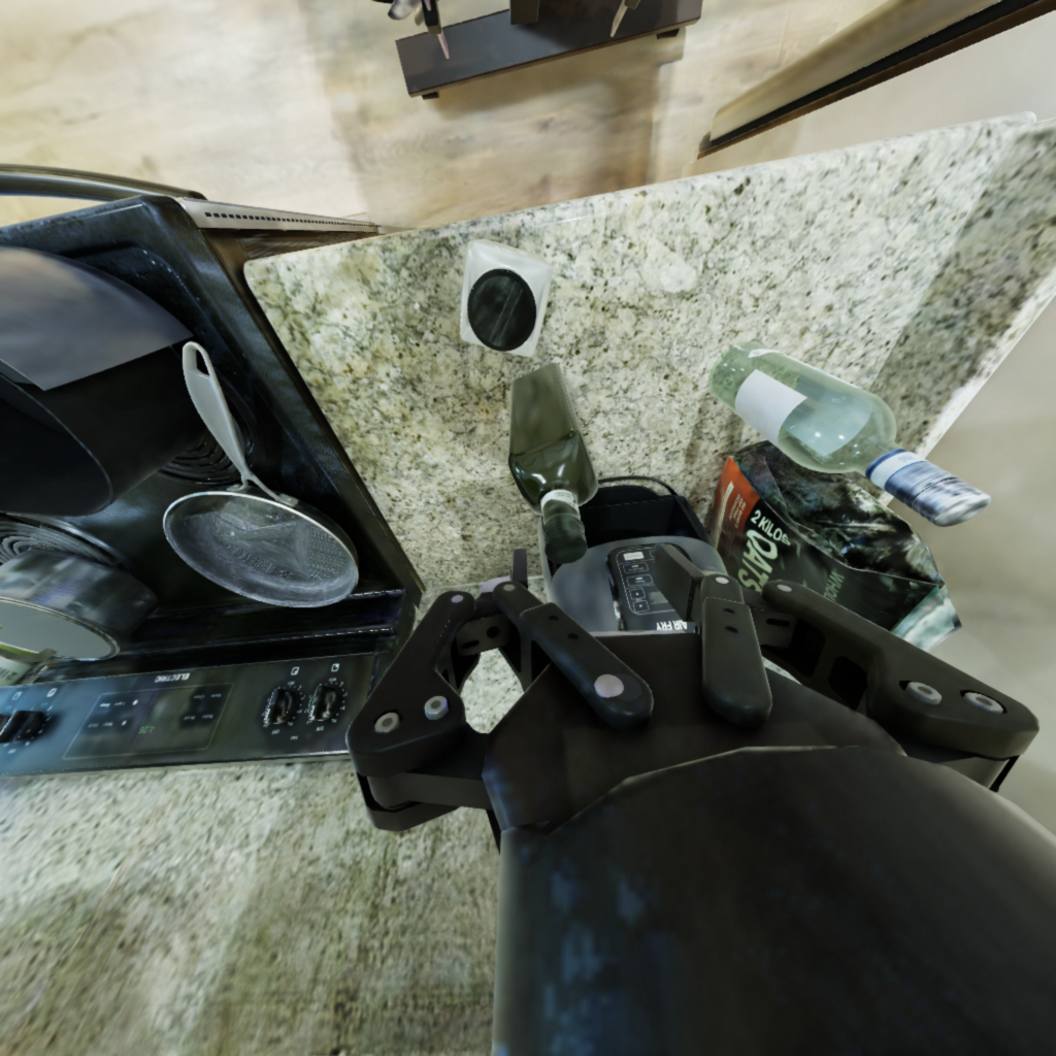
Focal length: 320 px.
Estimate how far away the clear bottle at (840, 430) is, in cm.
32.6
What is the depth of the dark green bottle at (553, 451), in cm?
28.4
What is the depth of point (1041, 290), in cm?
30.0
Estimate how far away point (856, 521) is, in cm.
38.0
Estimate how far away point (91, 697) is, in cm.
56.2
